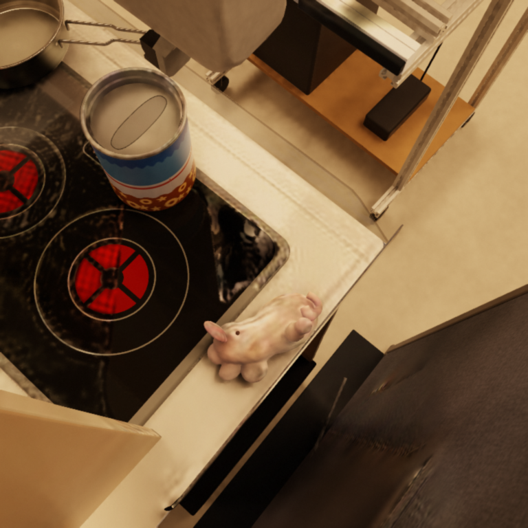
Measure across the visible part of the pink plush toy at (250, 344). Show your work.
Real size ≈ 7.5 cm
Endpoints: (209, 359), (317, 321)
Apparent size = √((317 − 209)² + (359 − 321)²) = 114 px
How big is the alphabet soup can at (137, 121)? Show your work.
Real size ≈ 9.9 cm
Endpoints: (112, 71), (178, 202)
Apparent size = √((178 − 112)² + (202 − 71)²) = 147 px
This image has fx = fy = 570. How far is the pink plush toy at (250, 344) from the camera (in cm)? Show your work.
Distance = focal length × real size ÷ apparent size = 570 × 7.5 ÷ 114 = 37.5 cm
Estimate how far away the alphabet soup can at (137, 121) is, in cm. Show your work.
Distance = focal length × real size ÷ apparent size = 570 × 9.9 ÷ 147 = 38.4 cm
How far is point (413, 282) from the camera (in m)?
1.127
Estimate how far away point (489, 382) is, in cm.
49.4
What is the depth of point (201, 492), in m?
0.792
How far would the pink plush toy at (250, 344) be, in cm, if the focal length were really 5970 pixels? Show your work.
Distance = focal length × real size ÷ apparent size = 5970 × 7.5 ÷ 114 = 392.8 cm
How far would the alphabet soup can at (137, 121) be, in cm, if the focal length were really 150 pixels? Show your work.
Distance = focal length × real size ÷ apparent size = 150 × 9.9 ÷ 147 = 10.1 cm
